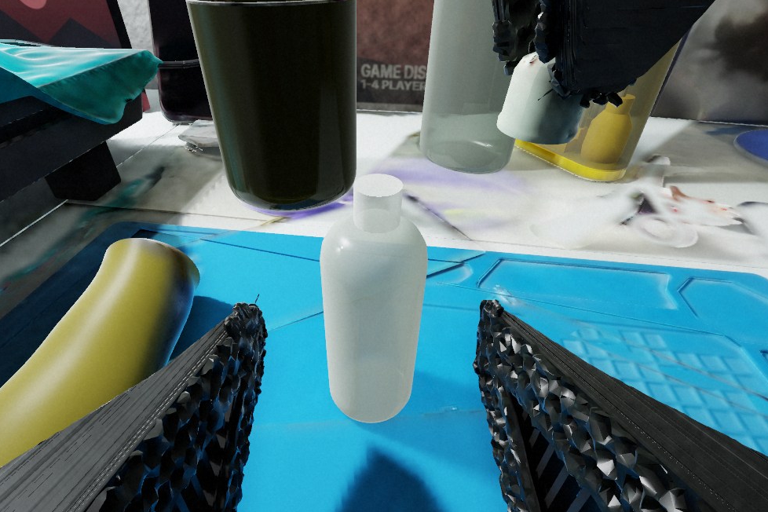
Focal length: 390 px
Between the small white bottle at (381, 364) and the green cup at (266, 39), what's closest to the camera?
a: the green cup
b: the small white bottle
b
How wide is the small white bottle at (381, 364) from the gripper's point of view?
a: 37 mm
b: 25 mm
b
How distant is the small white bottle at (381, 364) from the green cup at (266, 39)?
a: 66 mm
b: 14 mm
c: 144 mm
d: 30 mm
c
